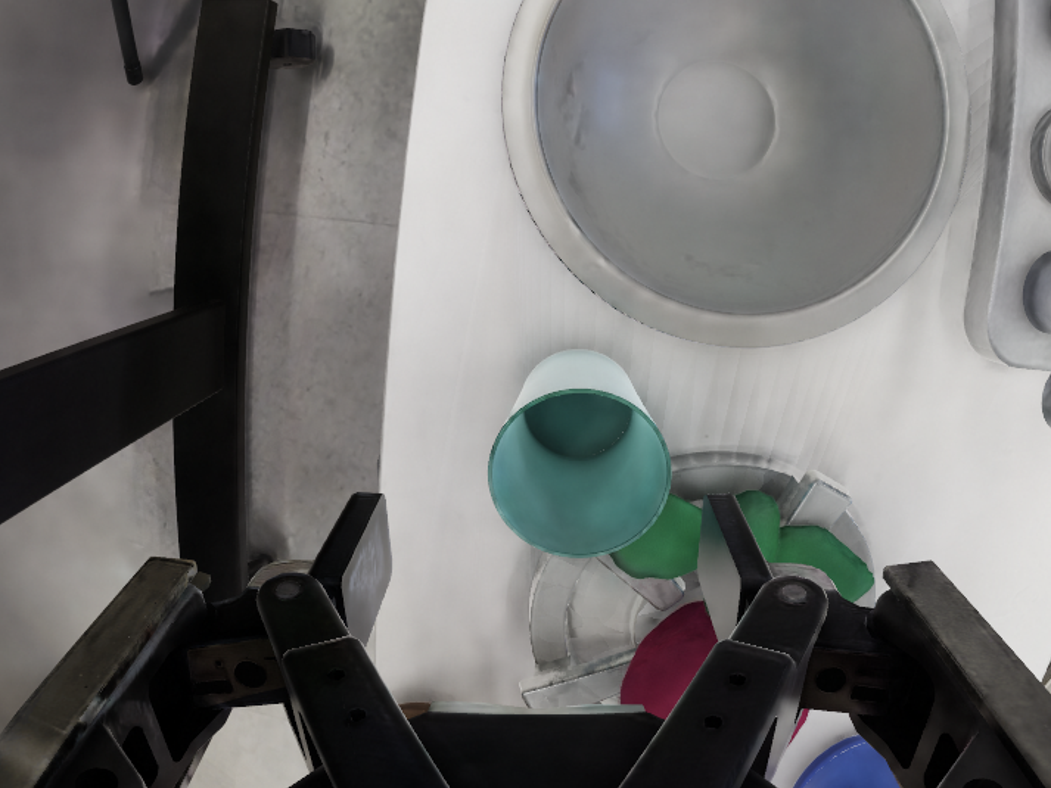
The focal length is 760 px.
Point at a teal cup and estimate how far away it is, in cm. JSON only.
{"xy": [581, 436], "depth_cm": 25.4}
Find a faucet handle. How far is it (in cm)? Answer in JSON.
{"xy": [1048, 292], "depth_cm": 21.8}
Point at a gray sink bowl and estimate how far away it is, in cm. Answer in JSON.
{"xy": [689, 146], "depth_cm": 30.4}
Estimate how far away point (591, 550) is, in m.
0.194
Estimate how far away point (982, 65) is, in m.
0.238
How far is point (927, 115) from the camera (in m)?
0.248
